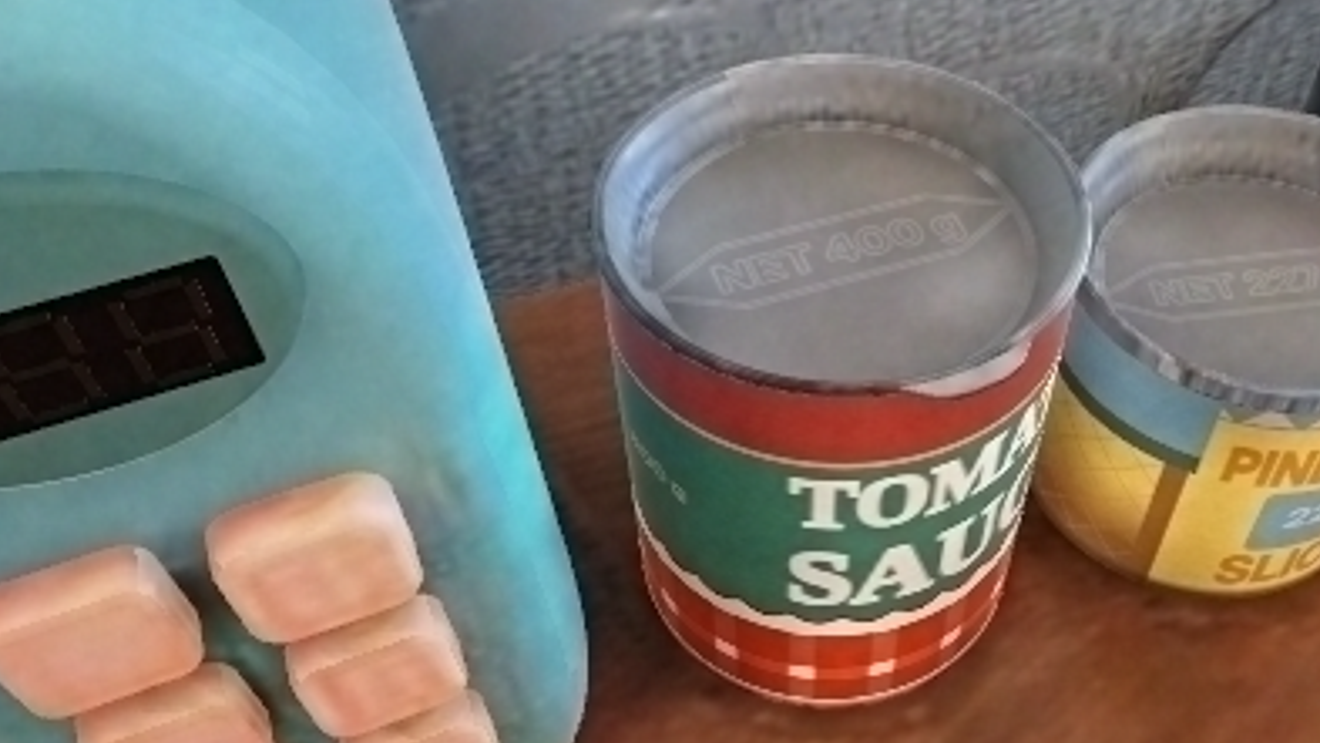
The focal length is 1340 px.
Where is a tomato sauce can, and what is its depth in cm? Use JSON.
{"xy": [790, 516], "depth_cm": 18.0}
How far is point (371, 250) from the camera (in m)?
0.112
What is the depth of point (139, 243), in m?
0.099
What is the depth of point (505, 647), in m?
0.162
